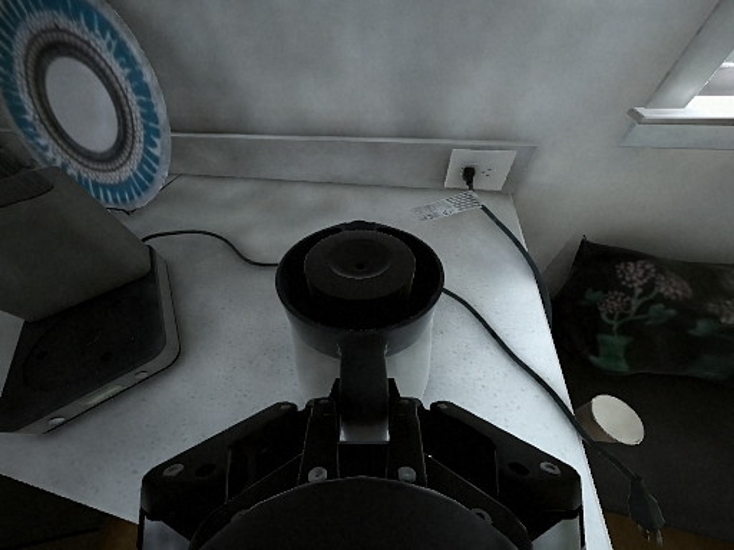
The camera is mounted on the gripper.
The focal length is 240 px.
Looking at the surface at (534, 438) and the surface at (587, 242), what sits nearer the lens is the surface at (534, 438).
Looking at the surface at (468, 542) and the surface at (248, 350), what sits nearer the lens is the surface at (468, 542).
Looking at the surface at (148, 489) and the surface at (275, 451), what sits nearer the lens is the surface at (148, 489).
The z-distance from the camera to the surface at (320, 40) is 0.421 metres.
